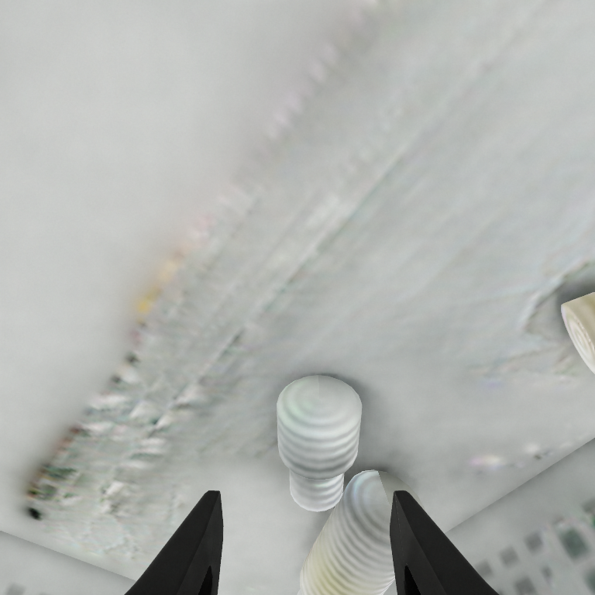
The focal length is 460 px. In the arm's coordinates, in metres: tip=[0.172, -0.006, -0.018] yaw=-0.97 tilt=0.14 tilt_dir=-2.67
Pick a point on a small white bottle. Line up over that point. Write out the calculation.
Small white bottle: pixel (304, 441)
Going straight down, the gripper lands at: (306, 450)
Offset right in the image ≈ -0.001 m
Offset up in the image ≈ 0.003 m
Image right, in the arm's axes = (cos(yaw), sin(yaw)) = (cos(-0.97), sin(-0.97)) = (0.565, -0.825)
Image up, in the arm's axes = (-sin(yaw), cos(yaw)) = (0.825, 0.565)
Move = offset right × image right + offset up × image up = -0.001 × (0.565, -0.825) + 0.003 × (0.825, 0.565) = (0.002, 0.003) m
Goal = tip + move = (0.172, -0.006) + (0.002, 0.003) = (0.174, -0.003) m
Length of the move = √(0.002² + 0.003²) = 0.004 m
Lined up before moving (within 0.02 m)? 0.004 < 0.02, so yes
